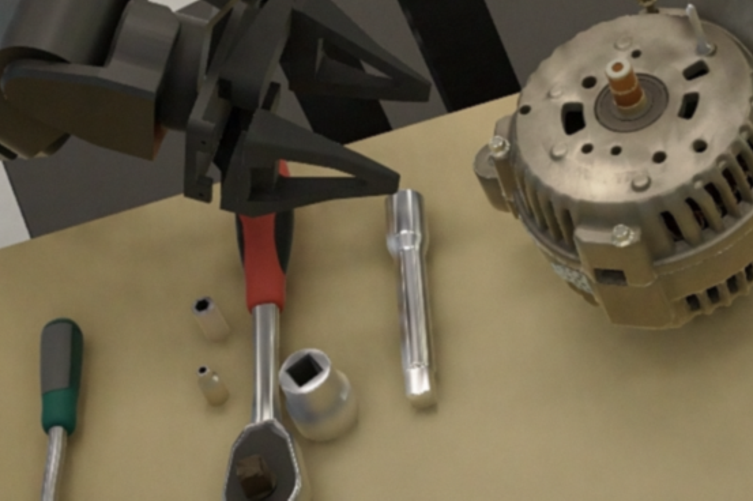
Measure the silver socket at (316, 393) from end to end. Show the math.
Actual size ≈ 4.6 cm
Endpoints: (294, 352), (339, 435)
Size in pixels = sqrt((339 - 294)^2 + (435 - 352)^2) = 94 px
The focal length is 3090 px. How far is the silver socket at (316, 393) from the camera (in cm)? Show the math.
Depth = focal length * actual size / size in pixels = 3090 * 4.6 / 94 = 151.2 cm
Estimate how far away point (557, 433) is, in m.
1.47
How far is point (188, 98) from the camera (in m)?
1.50
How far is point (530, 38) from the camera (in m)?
2.34
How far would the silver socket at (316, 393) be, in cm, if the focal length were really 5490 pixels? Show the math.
Depth = focal length * actual size / size in pixels = 5490 * 4.6 / 94 = 268.7 cm
